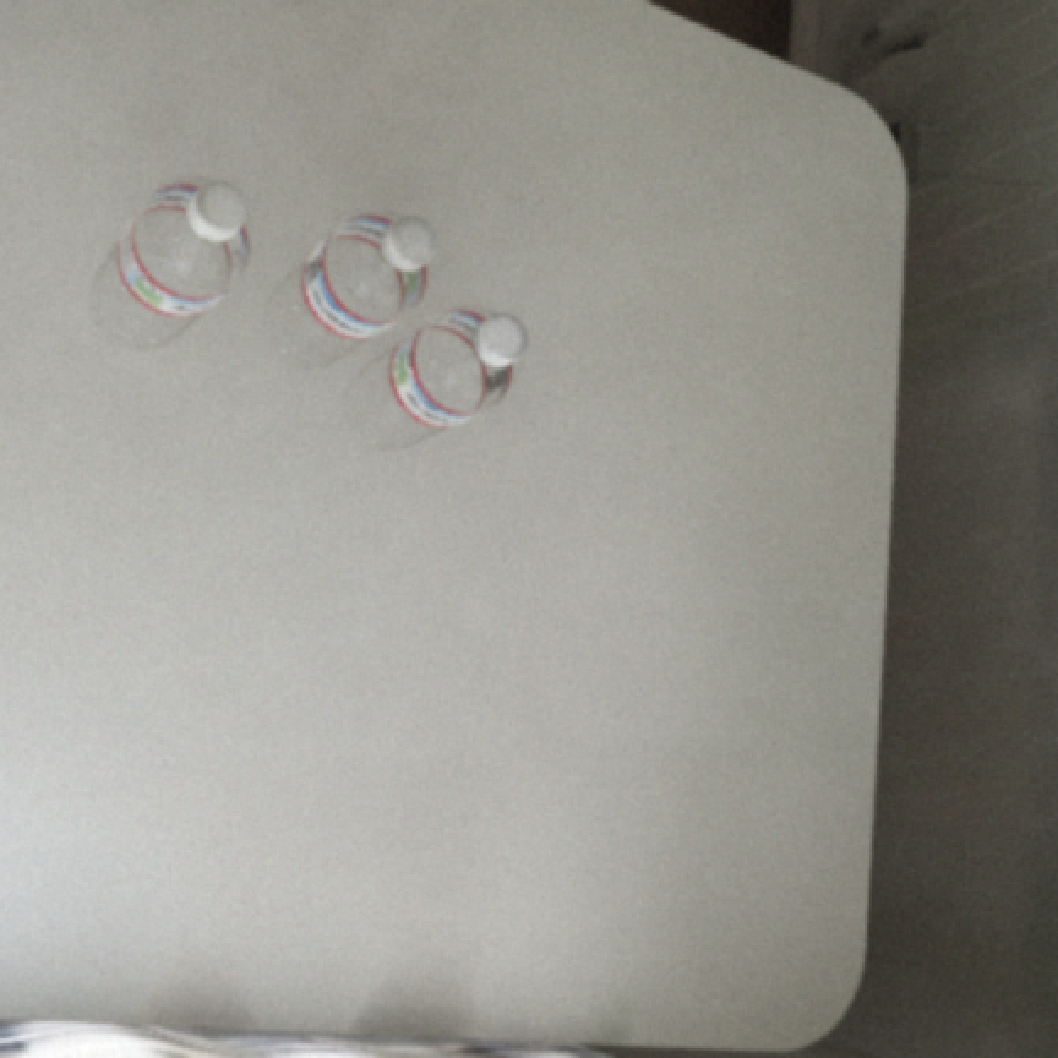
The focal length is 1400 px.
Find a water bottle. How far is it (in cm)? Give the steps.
Pixel: (331, 307)
Endpoints: (311, 253), (378, 335)
Size in pixels = sqrt((378 - 311)^2 + (335 - 253)^2) = 106 px
Real size ≈ 6.2 cm
Depth = focal length * real size / size in pixels = 1400 * 6.2 / 106 = 81.9 cm
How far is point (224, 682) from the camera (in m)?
0.884
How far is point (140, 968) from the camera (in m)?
0.836
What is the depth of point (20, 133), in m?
0.872
